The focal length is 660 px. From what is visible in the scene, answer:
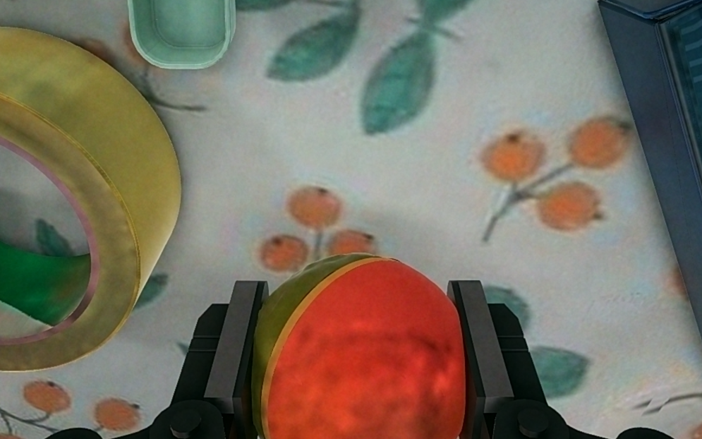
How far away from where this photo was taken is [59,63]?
0.199m

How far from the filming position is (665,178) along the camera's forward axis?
215mm

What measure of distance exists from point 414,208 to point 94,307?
11.2 centimetres

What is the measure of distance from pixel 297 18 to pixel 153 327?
14.2 centimetres

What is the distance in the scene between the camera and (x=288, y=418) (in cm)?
12.2

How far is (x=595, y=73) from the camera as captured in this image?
213mm

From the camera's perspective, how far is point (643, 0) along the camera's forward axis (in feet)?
0.587

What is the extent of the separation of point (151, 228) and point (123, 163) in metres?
0.023

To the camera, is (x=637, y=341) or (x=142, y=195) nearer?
(x=142, y=195)

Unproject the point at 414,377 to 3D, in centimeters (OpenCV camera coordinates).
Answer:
(1.1, 2.8, 12.1)

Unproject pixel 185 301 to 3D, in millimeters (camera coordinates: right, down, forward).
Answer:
(-66, 33, 266)

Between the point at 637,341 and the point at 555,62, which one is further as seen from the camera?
the point at 637,341

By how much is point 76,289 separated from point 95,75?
2.94 inches

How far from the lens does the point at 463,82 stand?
21.6 centimetres

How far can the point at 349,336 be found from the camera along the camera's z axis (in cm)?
12.1

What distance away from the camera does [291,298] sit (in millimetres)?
131

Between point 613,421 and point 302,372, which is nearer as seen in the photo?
point 302,372

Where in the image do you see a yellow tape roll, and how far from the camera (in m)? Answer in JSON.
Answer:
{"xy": [63, 125], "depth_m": 0.179}
